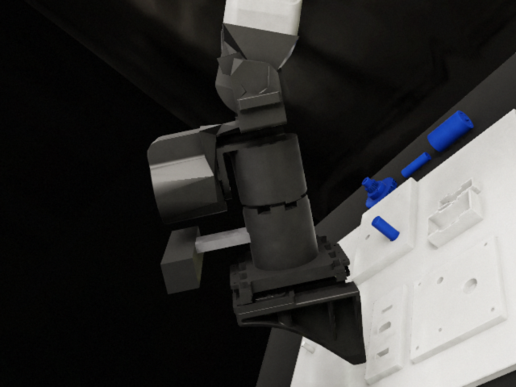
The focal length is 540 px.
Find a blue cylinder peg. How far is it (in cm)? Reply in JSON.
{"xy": [380, 225], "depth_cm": 70.8}
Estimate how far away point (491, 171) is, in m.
0.65
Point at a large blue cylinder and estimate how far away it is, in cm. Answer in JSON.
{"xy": [452, 134], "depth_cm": 78.2}
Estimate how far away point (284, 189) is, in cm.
42.6
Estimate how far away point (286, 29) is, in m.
0.40
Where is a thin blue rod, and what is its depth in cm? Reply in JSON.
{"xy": [409, 169], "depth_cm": 84.5}
